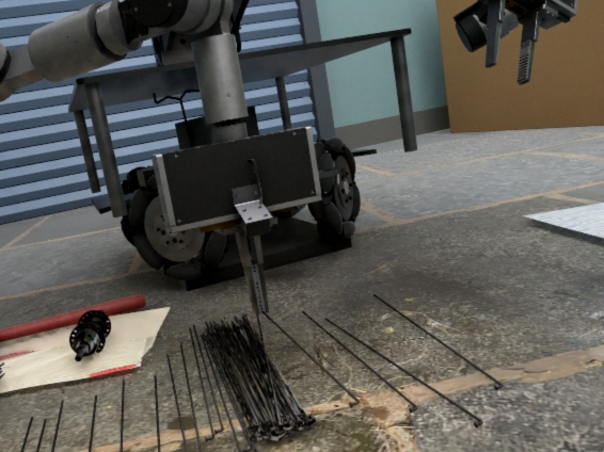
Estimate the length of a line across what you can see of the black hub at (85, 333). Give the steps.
Actual span ≈ 4.0 cm
Opposite edges: (75, 327), (104, 344)
Apparent span = √((104 - 75)² + (344 - 327)²) = 34 px
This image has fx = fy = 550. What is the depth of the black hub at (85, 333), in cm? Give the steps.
Distance from the camera = focal length × actual span / apparent span = 550 × 4.0 / 34 = 64.7 cm
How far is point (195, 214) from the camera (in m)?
0.535
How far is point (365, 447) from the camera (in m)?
0.401
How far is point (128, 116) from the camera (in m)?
2.322
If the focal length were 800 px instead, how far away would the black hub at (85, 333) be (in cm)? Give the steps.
Distance from the camera = focal length × actual span / apparent span = 800 × 4.0 / 34 = 94.1 cm
